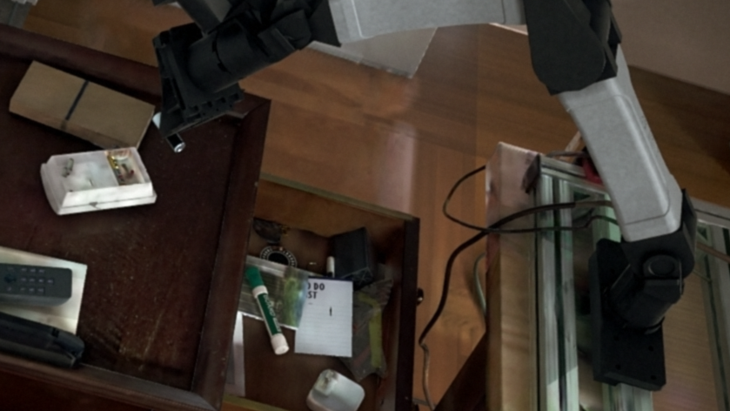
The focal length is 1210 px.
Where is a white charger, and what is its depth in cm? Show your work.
Location: (344, 400)
Endpoints: (314, 385), (356, 409)
Size in pixels = √((356 − 314)² + (409 − 385)²) = 48 px
Real size ≈ 5.8 cm
Depth = focal length × real size / size in pixels = 1210 × 5.8 / 48 = 146.2 cm
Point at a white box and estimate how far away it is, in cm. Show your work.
Location: (91, 189)
Endpoints: (44, 186), (147, 173)
Size in pixels = √((147 − 44)² + (186 − 173)²) = 104 px
Real size ≈ 12.0 cm
Depth = focal length × real size / size in pixels = 1210 × 12.0 / 104 = 139.6 cm
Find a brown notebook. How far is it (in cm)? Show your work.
Location: (117, 129)
Endpoints: (19, 85), (144, 133)
Size in pixels = √((144 − 19)² + (133 − 85)²) = 134 px
Real size ≈ 16.3 cm
Depth = focal length × real size / size in pixels = 1210 × 16.3 / 134 = 147.2 cm
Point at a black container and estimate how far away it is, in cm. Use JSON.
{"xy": [350, 264], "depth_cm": 156.8}
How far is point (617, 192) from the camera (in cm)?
120.2
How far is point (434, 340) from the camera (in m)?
2.32
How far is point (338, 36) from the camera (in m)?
1.16
